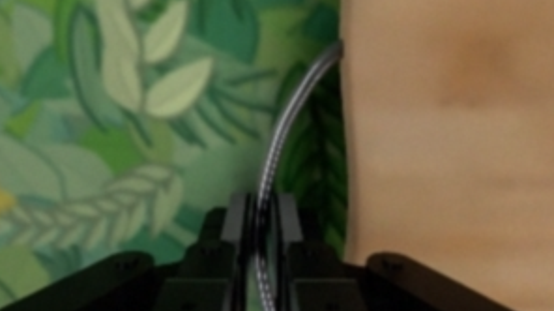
Question: Checking: how far is the point at (431, 225) from my camera right now (centimeters)? No need to be exact. Write numbers in words.
Answer: Fifteen centimetres

Question: Tell me the distance between the point at (210, 223) and the point at (102, 87). In centimeters, please. No need to be exact. Write numbers in words.
Answer: Six centimetres

Question: Give me the depth of the point at (143, 130). In centimeters, please. No need to be exact. Write numbers in words.
Answer: Fifteen centimetres

Question: Compute the depth difference, the point at (29, 265) minus the point at (418, 154). In centimeters, please. No need to be exact. Write numbers in words.
Answer: Three centimetres

Question: What is the distance between the camera and the point at (313, 30) (centimeters)? No need to be exact. Write numbers in words.
Answer: Fifteen centimetres

Question: Tell me the distance from the viewpoint to the point at (102, 87). In centimeters, please. No need to be exact. Write numbers in words.
Answer: Fifteen centimetres

Question: Now find how far the point at (313, 30) is from the point at (29, 265). In centimeters, please. No need to be exact. Write numbers in words.
Answer: Twelve centimetres

